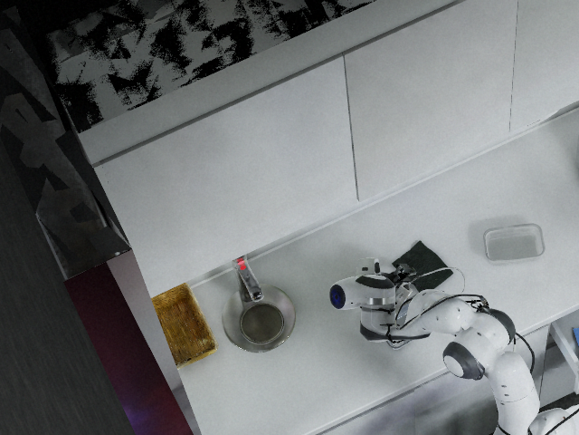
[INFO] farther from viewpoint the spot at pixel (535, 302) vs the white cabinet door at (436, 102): the spot at pixel (535, 302)
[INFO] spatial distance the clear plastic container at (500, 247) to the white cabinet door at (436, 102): 3.2 ft
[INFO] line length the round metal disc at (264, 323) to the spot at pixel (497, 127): 3.3 ft
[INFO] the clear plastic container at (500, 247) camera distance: 16.8 ft
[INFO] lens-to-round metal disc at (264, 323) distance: 16.6 ft
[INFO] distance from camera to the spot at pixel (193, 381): 16.5 ft
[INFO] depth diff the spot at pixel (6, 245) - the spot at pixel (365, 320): 5.0 ft
